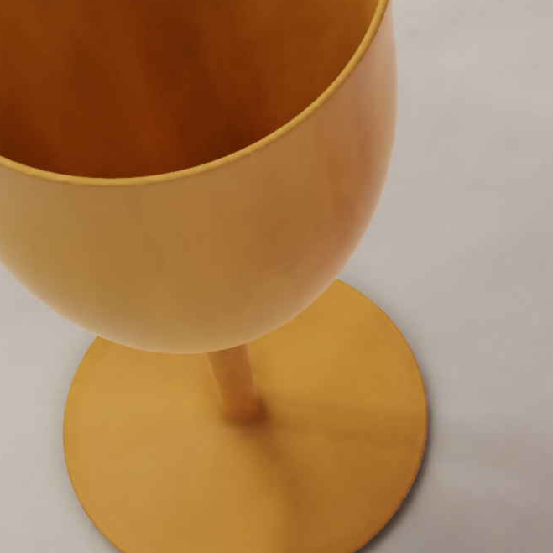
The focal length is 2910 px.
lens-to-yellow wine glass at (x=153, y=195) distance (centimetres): 44.6
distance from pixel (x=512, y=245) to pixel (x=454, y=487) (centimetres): 5.8
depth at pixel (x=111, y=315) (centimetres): 48.6
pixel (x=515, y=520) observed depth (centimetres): 59.0
